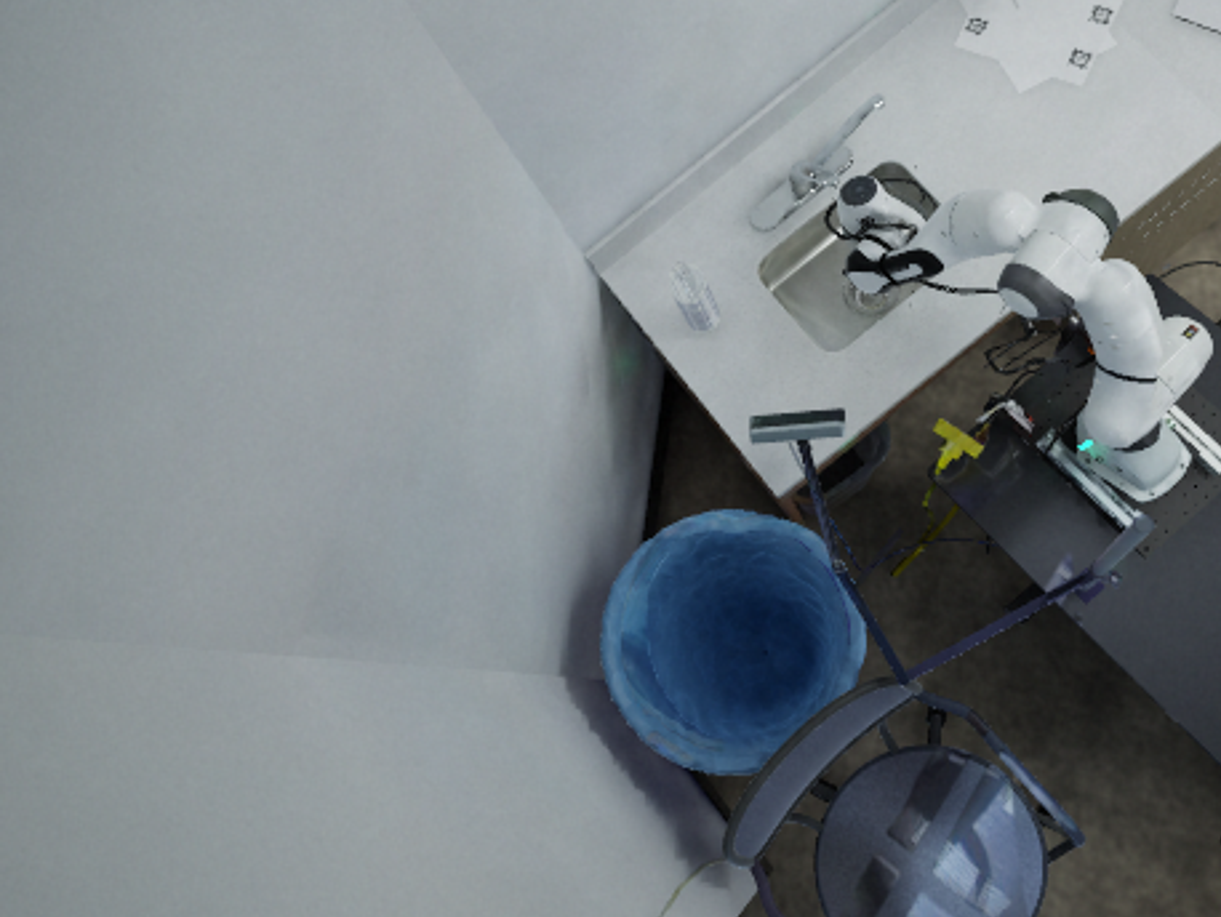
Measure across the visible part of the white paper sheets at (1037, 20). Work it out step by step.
True span ≈ 27.6 cm
Edge pixels: (975, 0), (1103, 41)
Span in pixels = √((1103 − 975)² + (41 − 0)²) = 134 px
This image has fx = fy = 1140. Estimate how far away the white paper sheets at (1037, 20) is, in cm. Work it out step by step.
Depth = focal length × true span ÷ span in pixels = 1140 × 27.6 ÷ 134 = 234.8 cm
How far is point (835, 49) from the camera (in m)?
2.323
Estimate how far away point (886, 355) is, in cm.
228.7
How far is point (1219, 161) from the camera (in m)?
2.474
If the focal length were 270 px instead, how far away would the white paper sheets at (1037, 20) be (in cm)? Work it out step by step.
Depth = focal length × true span ÷ span in pixels = 270 × 27.6 ÷ 134 = 55.6 cm
